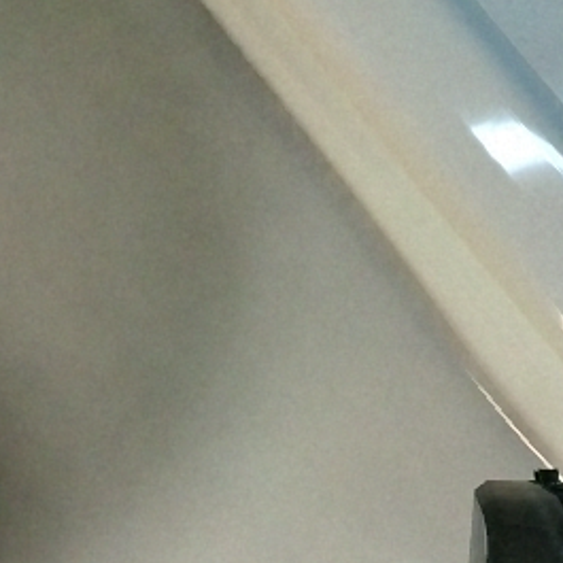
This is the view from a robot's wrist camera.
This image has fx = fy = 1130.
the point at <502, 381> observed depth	11 in
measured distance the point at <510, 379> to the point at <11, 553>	6 in
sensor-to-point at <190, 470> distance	12 in
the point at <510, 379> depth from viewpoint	11 in
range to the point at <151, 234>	12 in
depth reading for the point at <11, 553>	12 in
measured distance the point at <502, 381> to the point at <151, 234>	4 in
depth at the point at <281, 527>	12 in
